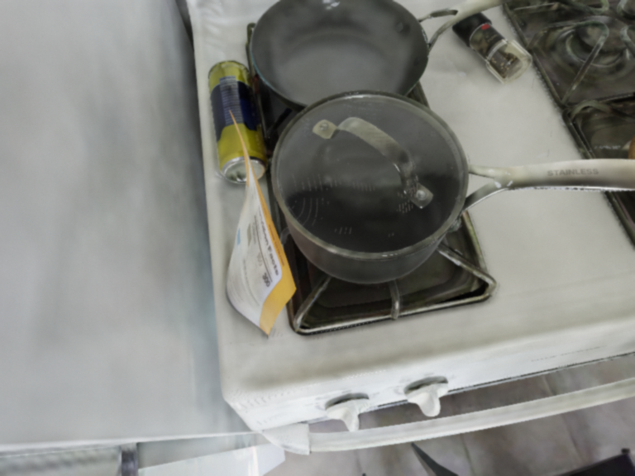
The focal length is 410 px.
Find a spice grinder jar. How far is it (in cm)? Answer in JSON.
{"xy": [495, 49], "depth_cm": 53.6}
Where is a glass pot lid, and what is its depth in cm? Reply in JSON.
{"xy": [358, 146], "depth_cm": 34.9}
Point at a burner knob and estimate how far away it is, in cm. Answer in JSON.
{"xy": [352, 408], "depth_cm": 42.8}
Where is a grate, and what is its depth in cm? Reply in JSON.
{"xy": [572, 88], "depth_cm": 51.5}
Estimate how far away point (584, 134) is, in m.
0.537
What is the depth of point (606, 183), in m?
0.323
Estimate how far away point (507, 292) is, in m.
0.440
